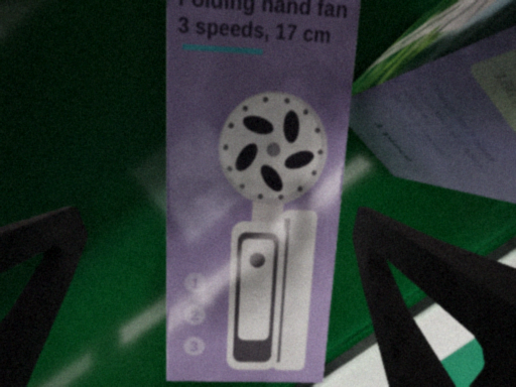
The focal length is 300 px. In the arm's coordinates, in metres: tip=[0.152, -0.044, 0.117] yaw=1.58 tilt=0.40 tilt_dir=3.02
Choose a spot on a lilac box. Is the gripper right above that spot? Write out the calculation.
Lilac box: pixel (264, 295)
Spot straight below the gripper: (223, 205)
Error right in the picture ≈ 0.019 m
Error up in the picture ≈ -0.044 m
Picture right, in the arm's axes = (cos(yaw), sin(yaw)) = (cos(1.58), sin(1.58)) = (-0.009, 1.000)
Picture up, in the arm's axes = (-sin(yaw), cos(yaw)) = (-1.000, -0.009)
Move = error right * picture right + error up * picture up = 0.019 * (-0.009, 1.000) + (-0.044) * (-1.000, -0.009) = (0.044, 0.019) m
Target = tip + move = (0.152, -0.044) + (0.044, 0.019) = (0.196, -0.025) m
Distance to move = sqrt(0.044^2 + 0.019^2) = 0.048 m
Lined up (within 0.02 m)? 0.048 >= 0.02, so no
